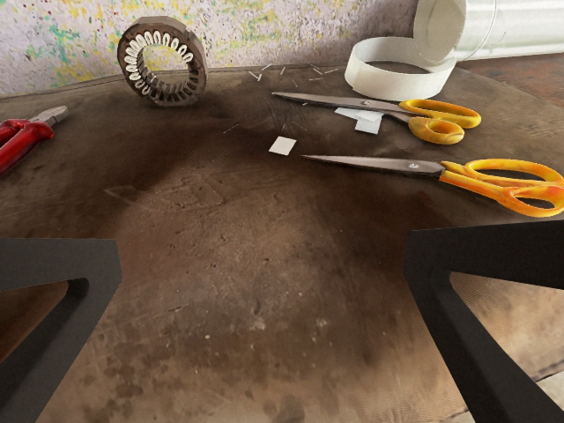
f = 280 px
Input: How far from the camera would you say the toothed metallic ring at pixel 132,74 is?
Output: approx. 33.9 cm
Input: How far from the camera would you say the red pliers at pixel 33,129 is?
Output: approx. 31.4 cm
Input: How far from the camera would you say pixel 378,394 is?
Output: approx. 22.6 cm
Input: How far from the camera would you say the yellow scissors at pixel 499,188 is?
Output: approx. 25.4 cm
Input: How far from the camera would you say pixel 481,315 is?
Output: approx. 22.9 cm
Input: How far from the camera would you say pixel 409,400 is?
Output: approx. 23.1 cm
